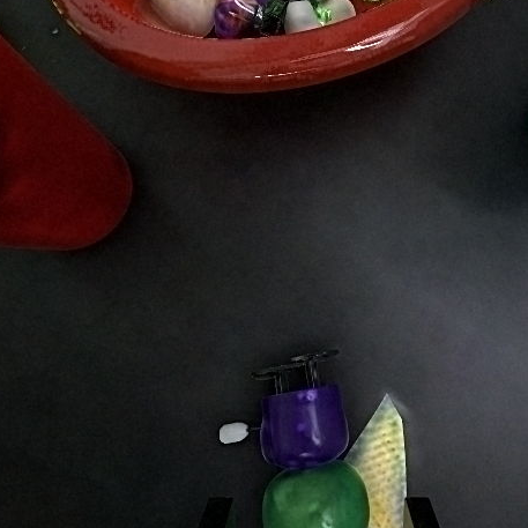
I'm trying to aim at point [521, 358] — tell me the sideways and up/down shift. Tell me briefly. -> 7.8 centimeters right and 2.9 centimeters up, roughly.
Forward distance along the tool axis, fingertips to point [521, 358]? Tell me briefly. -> Looks like 3.8 centimeters.
